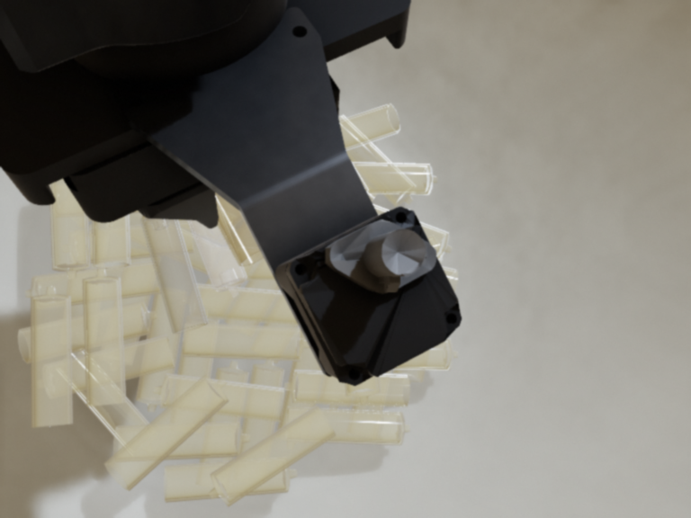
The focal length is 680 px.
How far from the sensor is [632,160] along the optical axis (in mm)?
287

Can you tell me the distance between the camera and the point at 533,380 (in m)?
0.29

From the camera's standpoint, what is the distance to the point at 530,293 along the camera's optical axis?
12.12 inches

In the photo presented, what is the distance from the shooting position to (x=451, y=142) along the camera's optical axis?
1.066 feet

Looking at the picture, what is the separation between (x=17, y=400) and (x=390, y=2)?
21.8 centimetres

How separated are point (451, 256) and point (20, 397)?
0.650ft

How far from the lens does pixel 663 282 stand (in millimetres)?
277

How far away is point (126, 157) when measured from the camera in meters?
0.15

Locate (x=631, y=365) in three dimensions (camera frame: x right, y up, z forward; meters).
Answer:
(0.115, -0.043, 0.276)

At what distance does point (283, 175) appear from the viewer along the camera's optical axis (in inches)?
5.50

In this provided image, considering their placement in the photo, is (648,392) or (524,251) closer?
(648,392)

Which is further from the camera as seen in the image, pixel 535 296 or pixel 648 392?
pixel 535 296

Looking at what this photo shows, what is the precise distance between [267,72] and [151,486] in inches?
7.99

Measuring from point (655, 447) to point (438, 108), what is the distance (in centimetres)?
17.3

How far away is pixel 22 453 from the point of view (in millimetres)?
269

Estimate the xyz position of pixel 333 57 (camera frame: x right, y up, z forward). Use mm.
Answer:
(-3, 48, 164)

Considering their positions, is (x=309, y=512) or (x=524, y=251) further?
(x=524, y=251)
